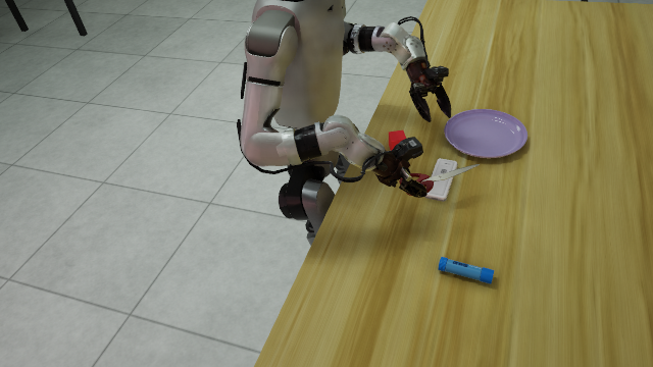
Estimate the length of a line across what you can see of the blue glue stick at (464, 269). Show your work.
Real size ≈ 9.8 cm
Edge pixels: (438, 263), (492, 277)
Apparent size = √((492 - 438)² + (277 - 263)²) = 56 px
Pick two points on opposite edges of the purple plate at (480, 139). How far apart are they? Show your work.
Real size ≈ 19.7 cm
Edge pixels: (444, 133), (527, 133)
Apparent size = 527 - 444 = 83 px
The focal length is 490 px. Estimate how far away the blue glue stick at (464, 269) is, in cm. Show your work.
Distance from the camera = focal length × real size / apparent size = 490 × 9.8 / 56 = 85.8 cm
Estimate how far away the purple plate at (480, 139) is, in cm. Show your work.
Distance from the camera = focal length × real size / apparent size = 490 × 19.7 / 83 = 116.3 cm
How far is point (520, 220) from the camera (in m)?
1.010
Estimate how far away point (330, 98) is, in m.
1.033
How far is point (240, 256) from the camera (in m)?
1.960
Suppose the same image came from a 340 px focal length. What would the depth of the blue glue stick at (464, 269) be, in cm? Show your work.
Distance from the camera = focal length × real size / apparent size = 340 × 9.8 / 56 = 59.5 cm
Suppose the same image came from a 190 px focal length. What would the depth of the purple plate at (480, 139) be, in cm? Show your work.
Distance from the camera = focal length × real size / apparent size = 190 × 19.7 / 83 = 45.1 cm
